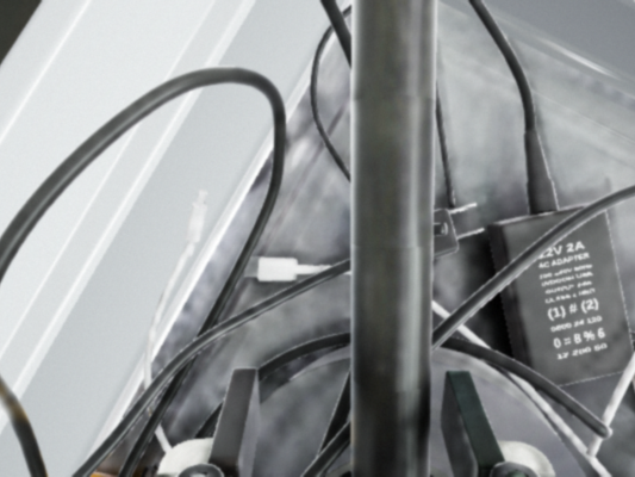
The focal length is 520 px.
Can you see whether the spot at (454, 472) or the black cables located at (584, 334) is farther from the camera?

the black cables located at (584, 334)

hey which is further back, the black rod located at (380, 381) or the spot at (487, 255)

the spot at (487, 255)

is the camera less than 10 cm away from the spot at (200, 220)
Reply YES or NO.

NO

